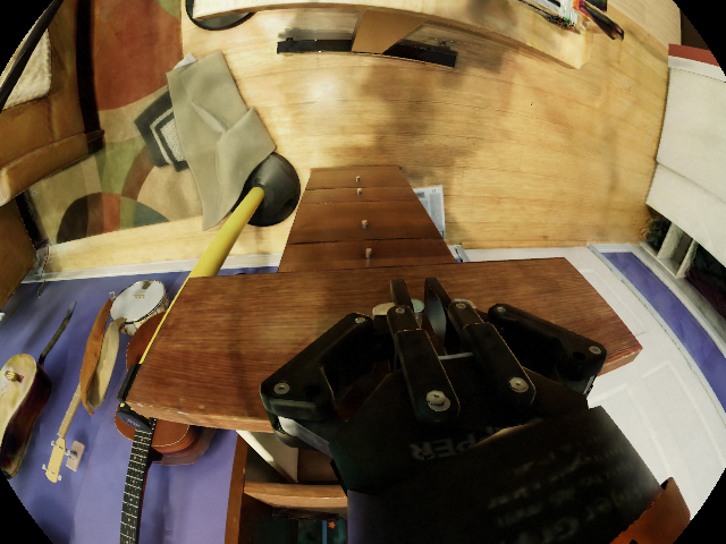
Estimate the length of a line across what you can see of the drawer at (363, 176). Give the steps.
Real span ≈ 35.3 cm
Edge pixels: (308, 179), (404, 175)
Span in the image = sqrt((404 - 308)^2 + (179 - 175)^2) = 96 px
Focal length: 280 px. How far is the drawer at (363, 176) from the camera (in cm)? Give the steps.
Depth = focal length * real span / span in the image = 280 * 35.3 / 96 = 103.0 cm
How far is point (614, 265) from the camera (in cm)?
125.1
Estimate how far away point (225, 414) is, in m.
0.118
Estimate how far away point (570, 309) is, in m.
0.171
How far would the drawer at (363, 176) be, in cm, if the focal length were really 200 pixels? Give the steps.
Depth = focal length * real span / span in the image = 200 * 35.3 / 96 = 73.5 cm
